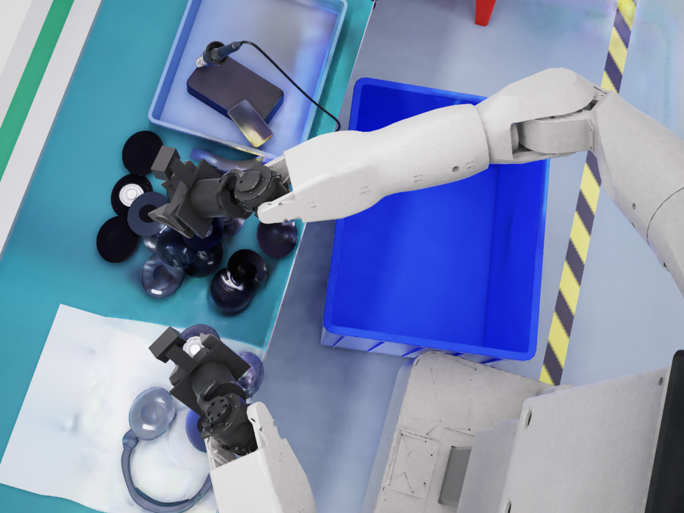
What's the length of the vector from the point at (160, 239) to the small rounded rectangular slab near (251, 119)? Reply in plain English.
approx 0.26 metres

What's the length of the vector from the point at (264, 226) to the speaker plate near (112, 239)? Reply in plain English.
approx 0.25 metres

What's the length of the vector from the dark blue-grey headphones near (147, 419) to the soldering iron stand near (234, 82)? Reply in plain English.
approx 0.58 metres

What's the length of the vector from the point at (536, 212) to the point at (205, 103)? Reply in plain English.
approx 0.80 metres

What's the length of the vector from the point at (481, 408) to the point at (256, 56)? Reply in plain English.
approx 0.88 metres

What's the camera depth reading for the point at (481, 408)? Reply in plain English.
Roughly 1.88 metres.

What is the distance between the camera and the soldering iron stand near (234, 82)? Reply in plain English.
Roughly 1.50 metres.

Find the distance between the speaker plate near (112, 239) and the camera. Reply in plain English.
It's roughly 1.43 metres from the lens.

